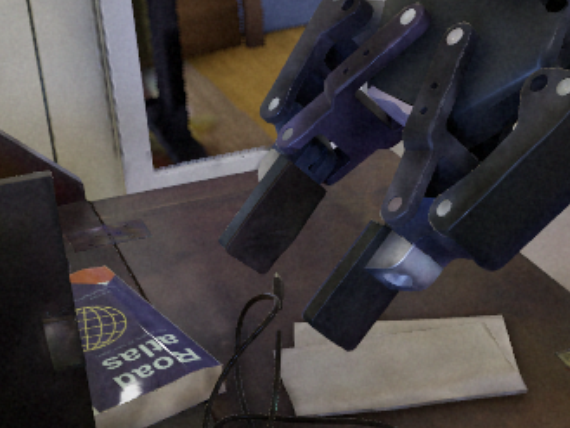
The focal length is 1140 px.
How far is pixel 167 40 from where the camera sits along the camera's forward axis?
5.202 feet

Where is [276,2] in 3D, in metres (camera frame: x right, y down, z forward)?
(-0.012, -0.302, 1.627)

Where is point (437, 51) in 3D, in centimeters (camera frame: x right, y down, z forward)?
(4.7, -5.0, 35.3)

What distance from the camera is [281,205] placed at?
0.39m

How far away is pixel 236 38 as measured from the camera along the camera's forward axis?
162.6cm

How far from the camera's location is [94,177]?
5.401 ft

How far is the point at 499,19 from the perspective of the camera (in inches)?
13.78

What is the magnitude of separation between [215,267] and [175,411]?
216 mm

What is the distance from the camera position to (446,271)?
996 millimetres

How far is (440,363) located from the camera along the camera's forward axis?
85.8cm

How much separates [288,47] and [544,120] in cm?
137.1

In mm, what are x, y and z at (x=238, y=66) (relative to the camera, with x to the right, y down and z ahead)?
(-67, -213, 1646)

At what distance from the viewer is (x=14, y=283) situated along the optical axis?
2.234 feet

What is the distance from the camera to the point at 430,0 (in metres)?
0.38
